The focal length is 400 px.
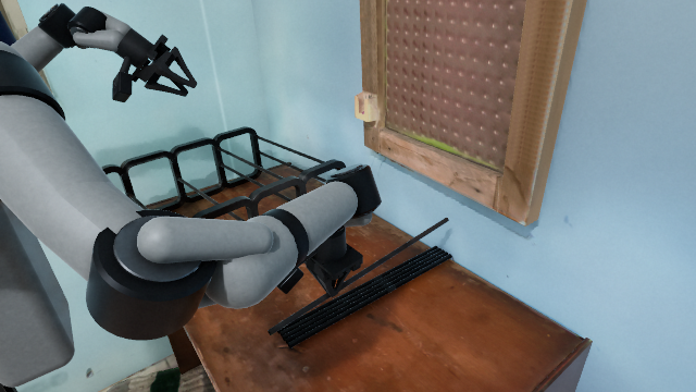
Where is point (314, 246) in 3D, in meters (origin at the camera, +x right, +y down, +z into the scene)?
(-0.035, 0.054, 0.426)

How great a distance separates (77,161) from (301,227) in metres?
0.199

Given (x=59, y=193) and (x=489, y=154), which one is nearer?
(x=59, y=193)

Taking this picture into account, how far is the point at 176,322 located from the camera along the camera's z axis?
0.317 m

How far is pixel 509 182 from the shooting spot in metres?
0.729

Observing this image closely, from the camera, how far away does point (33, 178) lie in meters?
0.305

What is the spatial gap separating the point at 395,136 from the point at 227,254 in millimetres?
702

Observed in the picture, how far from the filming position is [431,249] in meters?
1.025

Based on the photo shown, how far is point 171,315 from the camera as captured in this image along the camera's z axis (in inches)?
11.89

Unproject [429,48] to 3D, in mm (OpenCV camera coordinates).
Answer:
(167, -303, 823)

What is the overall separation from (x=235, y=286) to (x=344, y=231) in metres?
0.313

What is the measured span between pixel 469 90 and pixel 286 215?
0.525 metres

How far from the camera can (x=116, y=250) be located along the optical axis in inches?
11.26

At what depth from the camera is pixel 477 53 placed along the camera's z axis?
2.407 ft

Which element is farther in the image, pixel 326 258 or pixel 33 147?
pixel 326 258

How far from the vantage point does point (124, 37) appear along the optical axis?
0.734 metres

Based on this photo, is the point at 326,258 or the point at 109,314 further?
the point at 326,258
